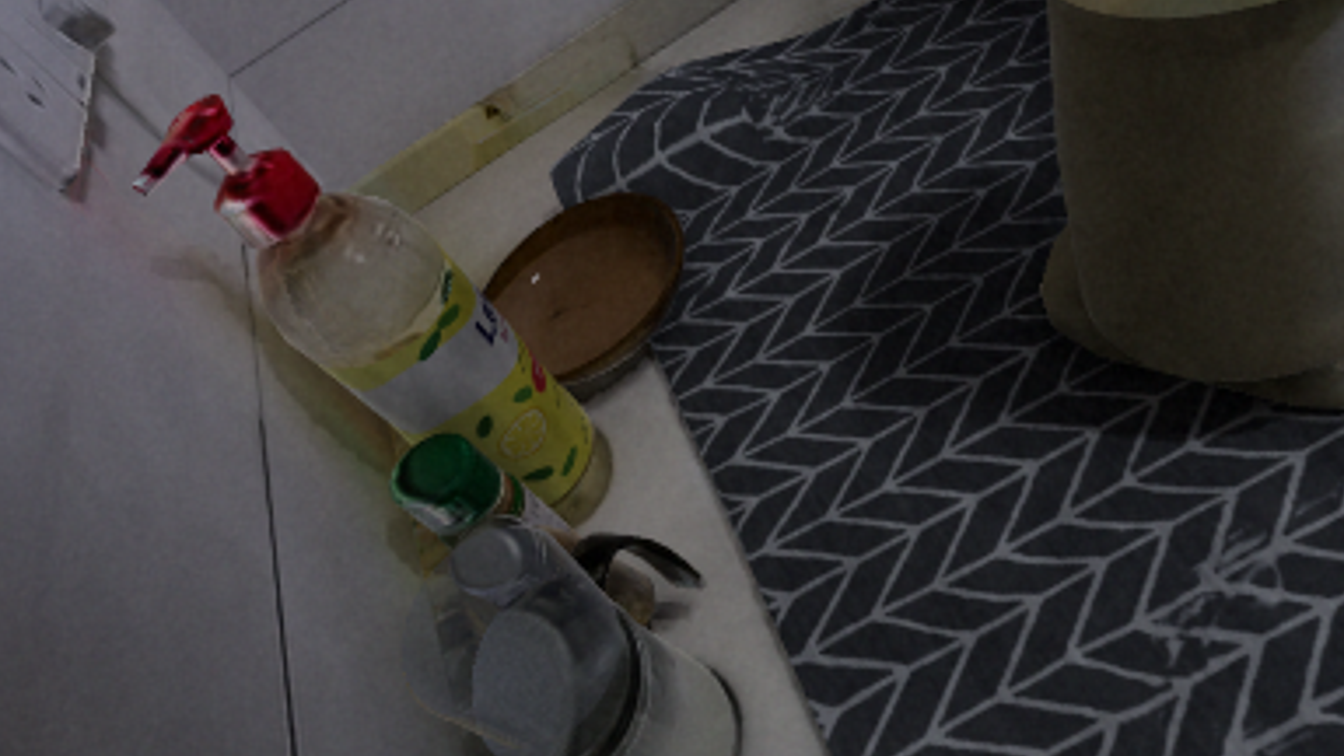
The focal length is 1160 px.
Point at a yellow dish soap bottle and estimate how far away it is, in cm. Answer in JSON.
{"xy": [393, 306], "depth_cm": 47.9}
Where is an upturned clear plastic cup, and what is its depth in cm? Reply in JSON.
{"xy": [533, 659], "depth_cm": 38.5}
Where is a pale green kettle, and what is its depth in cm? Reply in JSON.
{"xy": [1216, 8], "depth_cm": 32.8}
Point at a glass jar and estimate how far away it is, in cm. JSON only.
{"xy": [684, 743], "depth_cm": 44.1}
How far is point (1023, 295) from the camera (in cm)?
56.0
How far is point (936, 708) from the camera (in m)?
0.446
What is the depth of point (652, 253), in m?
0.692
